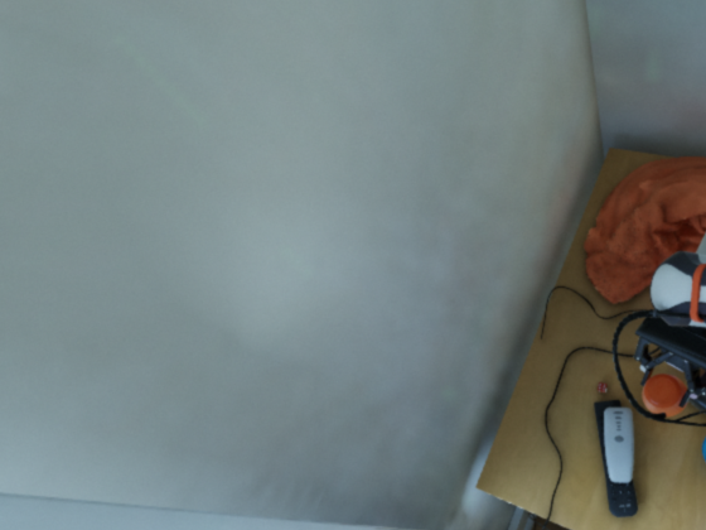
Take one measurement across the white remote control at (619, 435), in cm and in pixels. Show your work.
Actual size ≈ 13.3 cm
Opposite edges: (619, 407), (619, 481)
Size in the image = 481 - 407 = 74 px
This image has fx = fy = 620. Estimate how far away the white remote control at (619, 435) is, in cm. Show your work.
Depth = focal length * actual size / size in the image = 620 * 13.3 / 74 = 111.4 cm
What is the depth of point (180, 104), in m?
0.44
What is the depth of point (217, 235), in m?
0.50
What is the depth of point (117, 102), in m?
0.40
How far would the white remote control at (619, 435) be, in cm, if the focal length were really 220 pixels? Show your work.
Depth = focal length * actual size / size in the image = 220 * 13.3 / 74 = 39.5 cm
